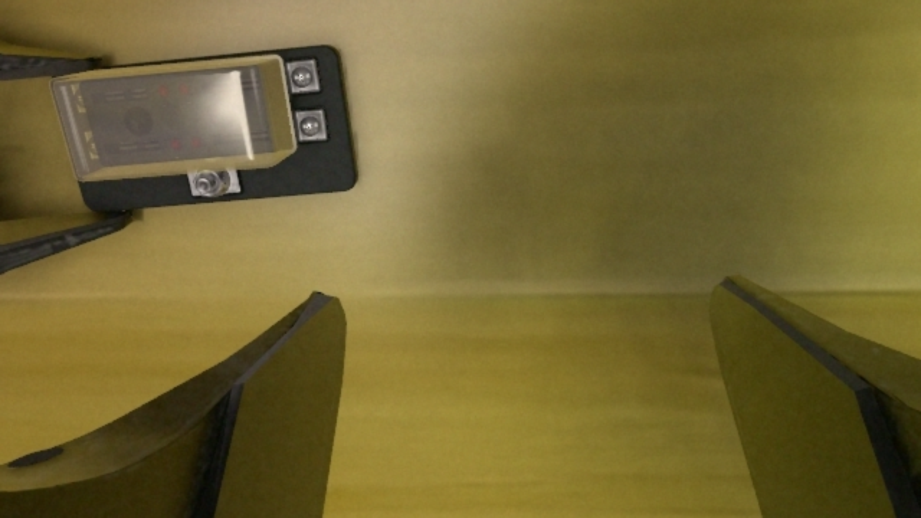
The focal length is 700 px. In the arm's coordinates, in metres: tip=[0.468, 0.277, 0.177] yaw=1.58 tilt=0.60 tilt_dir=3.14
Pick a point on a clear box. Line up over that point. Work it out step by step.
Clear box: pixel (114, 124)
Going straight down, the gripper lands at: (505, 163)
Error right in the picture ~ -0.118 m
Error up in the picture ~ 0.027 m
Picture right, in the arm's axes = (cos(yaw), sin(yaw)) = (cos(1.58), sin(1.58)) = (-0.009, 1.000)
Picture up, in the arm's axes = (-sin(yaw), cos(yaw)) = (-1.000, -0.009)
Move = error right * picture right + error up * picture up = -0.118 * (-0.009, 1.000) + 0.027 * (-1.000, -0.009) = (-0.026, -0.118) m
Goal = tip + move = (0.468, 0.277) + (-0.026, -0.118) = (0.442, 0.159) m
Distance to move = sqrt((-0.026)**2 + (-0.118)**2) = 0.121 m
Lined up before moving (within 0.02 m)? 0.121 >= 0.02, so no
